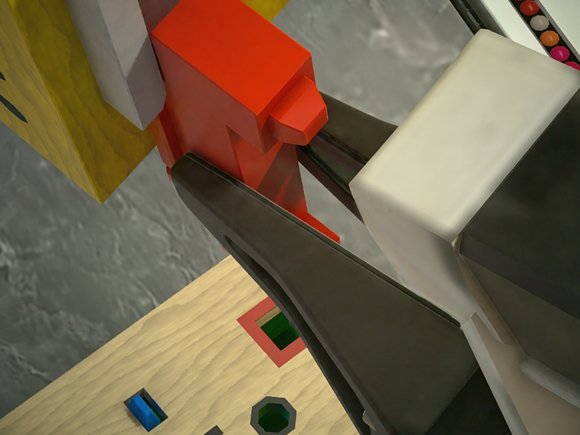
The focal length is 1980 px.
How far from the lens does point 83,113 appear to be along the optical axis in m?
0.350

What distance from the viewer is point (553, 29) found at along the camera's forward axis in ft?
2.487

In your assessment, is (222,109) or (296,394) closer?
(222,109)

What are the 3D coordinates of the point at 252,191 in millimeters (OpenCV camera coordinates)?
(-7, -5, 359)

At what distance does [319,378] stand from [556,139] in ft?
1.059

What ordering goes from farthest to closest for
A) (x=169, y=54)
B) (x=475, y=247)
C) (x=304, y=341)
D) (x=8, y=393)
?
(x=8, y=393), (x=304, y=341), (x=169, y=54), (x=475, y=247)

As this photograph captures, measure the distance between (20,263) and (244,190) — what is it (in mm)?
353

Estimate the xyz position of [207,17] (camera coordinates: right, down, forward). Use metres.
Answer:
(-0.013, -0.032, 0.323)

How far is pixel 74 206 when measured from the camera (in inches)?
28.07

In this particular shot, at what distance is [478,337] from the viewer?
275 millimetres

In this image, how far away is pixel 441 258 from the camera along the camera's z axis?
0.263 metres

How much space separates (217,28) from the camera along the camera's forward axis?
1.056 ft

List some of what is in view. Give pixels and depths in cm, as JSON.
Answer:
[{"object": "blue panel", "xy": [135, 408], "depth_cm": 56.7}]

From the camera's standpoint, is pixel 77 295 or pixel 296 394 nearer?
pixel 296 394

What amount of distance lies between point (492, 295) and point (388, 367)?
6.7 centimetres

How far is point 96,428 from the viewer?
568 millimetres

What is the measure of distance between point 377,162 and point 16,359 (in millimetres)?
431

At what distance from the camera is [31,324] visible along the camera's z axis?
0.691 meters
